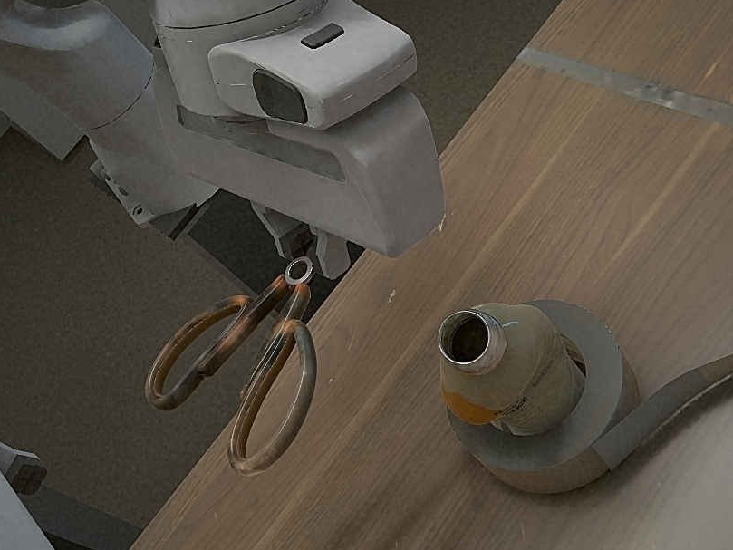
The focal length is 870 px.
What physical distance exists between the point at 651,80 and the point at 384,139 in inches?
17.81

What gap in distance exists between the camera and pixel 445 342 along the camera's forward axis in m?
0.532

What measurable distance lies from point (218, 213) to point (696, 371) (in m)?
0.570

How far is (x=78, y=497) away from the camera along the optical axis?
204.9cm

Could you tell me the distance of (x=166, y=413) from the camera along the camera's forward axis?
2.052 metres

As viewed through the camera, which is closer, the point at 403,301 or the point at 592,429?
the point at 592,429

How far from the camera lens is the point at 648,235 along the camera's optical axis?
68.6cm

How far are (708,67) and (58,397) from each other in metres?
1.941

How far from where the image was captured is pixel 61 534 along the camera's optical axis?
101.5 cm

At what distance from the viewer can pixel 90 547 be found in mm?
1045

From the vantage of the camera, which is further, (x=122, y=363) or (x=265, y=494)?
(x=122, y=363)

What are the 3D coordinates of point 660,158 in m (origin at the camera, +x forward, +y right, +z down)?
(0.717, 0.241, -0.096)

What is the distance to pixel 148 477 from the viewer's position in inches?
77.87

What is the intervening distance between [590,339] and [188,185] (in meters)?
0.509

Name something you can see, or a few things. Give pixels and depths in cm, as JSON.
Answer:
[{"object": "scissors", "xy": [294, 275], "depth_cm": 51.3}]

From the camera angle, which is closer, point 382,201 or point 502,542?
point 382,201

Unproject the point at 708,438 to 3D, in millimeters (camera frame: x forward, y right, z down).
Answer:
(589, 228, 109)

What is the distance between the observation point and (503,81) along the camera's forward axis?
0.845 m
